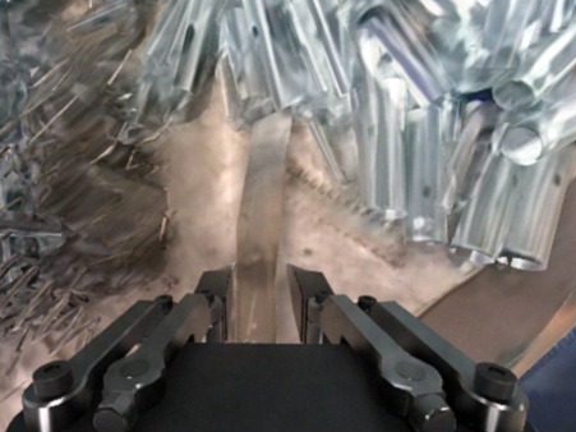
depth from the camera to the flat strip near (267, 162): 18.5 cm
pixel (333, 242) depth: 18.6 cm
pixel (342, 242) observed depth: 18.6 cm
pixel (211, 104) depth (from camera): 20.0 cm
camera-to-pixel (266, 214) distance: 17.8 cm
